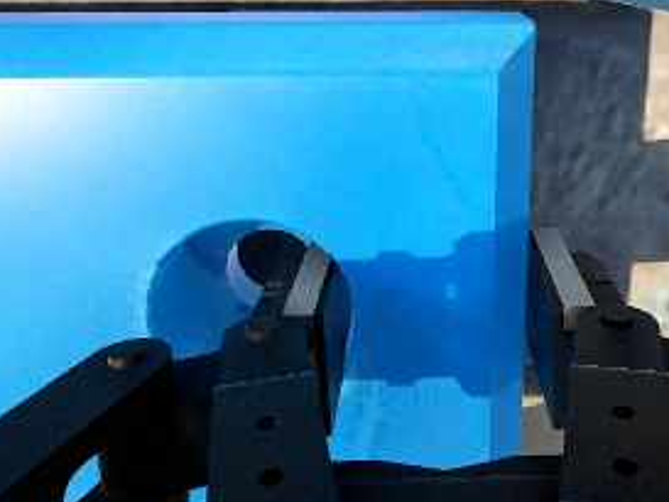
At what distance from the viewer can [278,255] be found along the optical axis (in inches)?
8.06

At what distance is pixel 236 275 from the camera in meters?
0.174

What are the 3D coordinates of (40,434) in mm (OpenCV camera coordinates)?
(-34, 21, 100)

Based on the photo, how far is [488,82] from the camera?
0.412 feet

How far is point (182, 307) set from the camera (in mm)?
166

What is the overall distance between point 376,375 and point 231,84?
0.201ft

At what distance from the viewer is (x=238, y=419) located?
0.089m

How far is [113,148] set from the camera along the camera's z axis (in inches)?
5.39

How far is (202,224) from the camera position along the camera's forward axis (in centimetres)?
14.1

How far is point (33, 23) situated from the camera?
0.456 feet

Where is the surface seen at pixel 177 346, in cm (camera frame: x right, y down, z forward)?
(-3.0, 1.8, 15.9)

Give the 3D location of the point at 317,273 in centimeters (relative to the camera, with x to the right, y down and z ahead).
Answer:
(-0.2, 0.3, 13.9)

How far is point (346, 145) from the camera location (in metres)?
0.133
